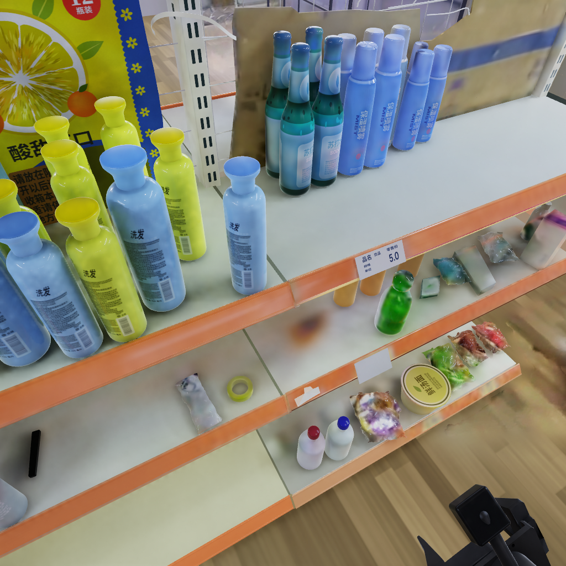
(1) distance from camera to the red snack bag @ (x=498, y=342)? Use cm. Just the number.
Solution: 144.8
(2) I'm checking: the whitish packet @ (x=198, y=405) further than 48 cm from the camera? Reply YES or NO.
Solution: YES
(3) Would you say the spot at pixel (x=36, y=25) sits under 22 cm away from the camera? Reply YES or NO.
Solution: NO
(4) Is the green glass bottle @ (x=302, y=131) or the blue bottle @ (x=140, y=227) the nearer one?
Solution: blue bottle
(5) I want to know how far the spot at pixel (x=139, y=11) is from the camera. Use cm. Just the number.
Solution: 52.7
